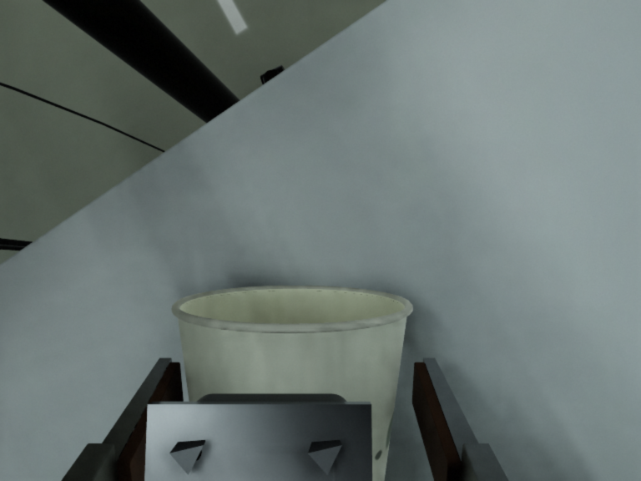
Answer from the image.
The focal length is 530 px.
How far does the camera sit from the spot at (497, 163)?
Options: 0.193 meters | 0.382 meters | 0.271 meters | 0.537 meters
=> 0.193 meters
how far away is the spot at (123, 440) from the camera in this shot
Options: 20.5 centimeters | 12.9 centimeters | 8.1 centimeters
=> 12.9 centimeters
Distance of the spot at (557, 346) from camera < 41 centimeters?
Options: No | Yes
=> Yes
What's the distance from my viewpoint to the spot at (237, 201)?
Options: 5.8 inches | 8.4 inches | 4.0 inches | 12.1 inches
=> 8.4 inches
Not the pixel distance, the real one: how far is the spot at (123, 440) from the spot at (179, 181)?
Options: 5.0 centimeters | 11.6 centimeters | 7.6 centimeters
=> 11.6 centimeters
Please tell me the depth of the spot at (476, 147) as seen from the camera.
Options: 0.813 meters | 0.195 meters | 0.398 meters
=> 0.195 meters
